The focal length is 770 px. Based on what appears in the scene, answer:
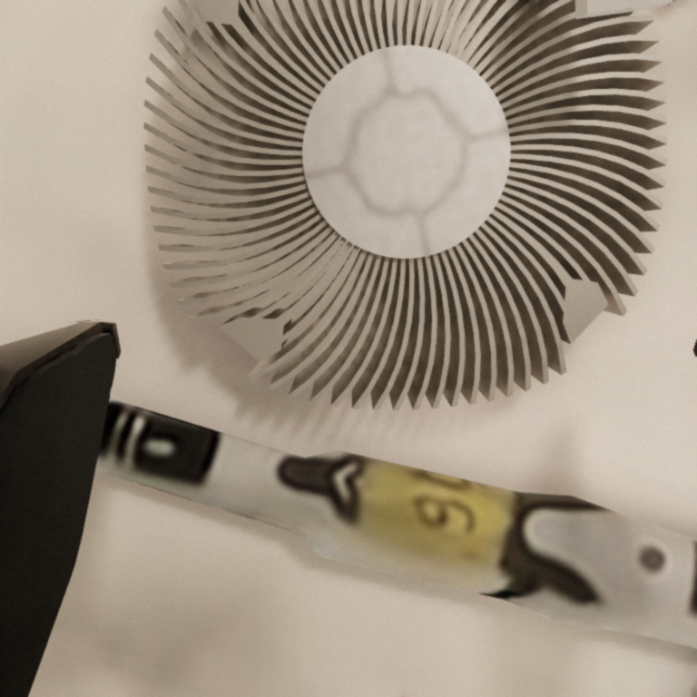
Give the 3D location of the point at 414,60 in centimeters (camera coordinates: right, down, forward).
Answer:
(1.0, -4.5, 12.0)

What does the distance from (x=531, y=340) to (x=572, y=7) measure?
56mm

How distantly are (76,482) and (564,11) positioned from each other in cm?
10.5

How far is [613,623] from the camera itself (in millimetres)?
138

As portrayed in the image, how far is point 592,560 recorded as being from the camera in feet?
0.437

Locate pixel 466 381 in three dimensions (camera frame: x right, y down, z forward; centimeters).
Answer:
(2.1, 0.6, 13.5)

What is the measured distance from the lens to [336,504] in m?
0.134

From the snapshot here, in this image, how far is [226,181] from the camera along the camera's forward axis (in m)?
0.142

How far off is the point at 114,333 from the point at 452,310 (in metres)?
0.057

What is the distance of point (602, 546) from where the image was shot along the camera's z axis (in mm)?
134

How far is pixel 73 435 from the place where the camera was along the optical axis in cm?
9.1

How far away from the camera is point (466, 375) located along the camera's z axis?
0.450ft

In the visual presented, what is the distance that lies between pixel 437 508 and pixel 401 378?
24 millimetres

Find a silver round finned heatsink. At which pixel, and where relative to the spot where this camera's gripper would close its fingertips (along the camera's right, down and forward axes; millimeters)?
(348, 100), offset (-10, -37, 11)

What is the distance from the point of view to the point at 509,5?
0.395 ft
